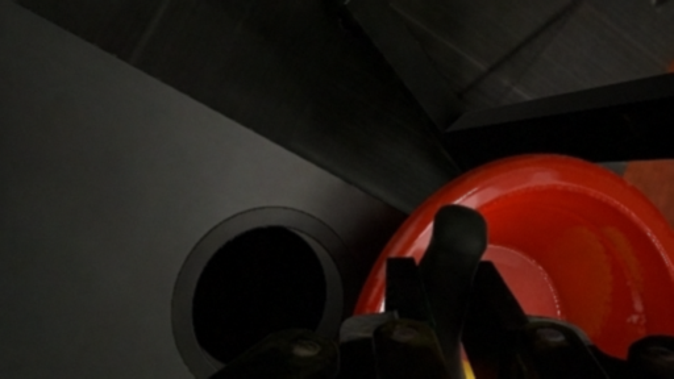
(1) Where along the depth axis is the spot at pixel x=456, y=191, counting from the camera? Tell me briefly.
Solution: Estimated at 26 cm.
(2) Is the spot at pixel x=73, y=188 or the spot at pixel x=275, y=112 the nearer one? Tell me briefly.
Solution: The spot at pixel x=73, y=188.
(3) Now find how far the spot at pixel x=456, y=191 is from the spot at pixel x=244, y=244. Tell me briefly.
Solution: 16 cm
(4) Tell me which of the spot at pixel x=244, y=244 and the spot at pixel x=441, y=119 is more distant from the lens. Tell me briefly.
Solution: Probably the spot at pixel x=441, y=119.
